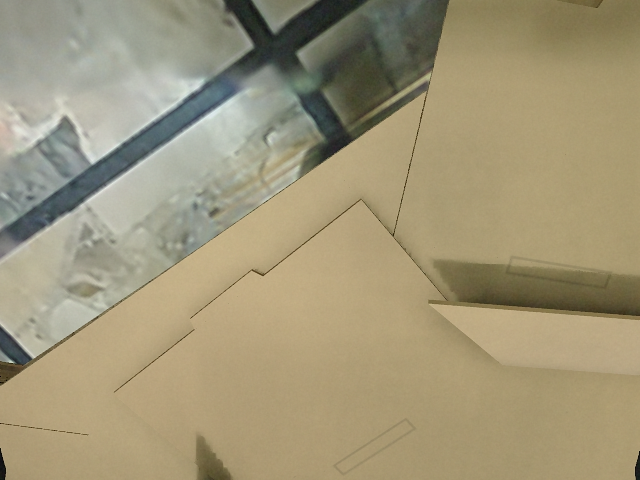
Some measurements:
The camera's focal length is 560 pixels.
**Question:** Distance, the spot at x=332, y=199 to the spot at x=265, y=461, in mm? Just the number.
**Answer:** 113

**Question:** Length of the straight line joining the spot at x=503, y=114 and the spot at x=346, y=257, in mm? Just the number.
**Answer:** 68

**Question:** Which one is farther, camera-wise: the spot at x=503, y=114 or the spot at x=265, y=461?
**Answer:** spot at x=265, y=461

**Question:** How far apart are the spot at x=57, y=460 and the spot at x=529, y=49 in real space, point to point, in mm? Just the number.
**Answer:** 231

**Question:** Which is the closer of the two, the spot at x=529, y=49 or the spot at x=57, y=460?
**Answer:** spot at x=529, y=49

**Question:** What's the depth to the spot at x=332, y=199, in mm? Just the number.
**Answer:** 186

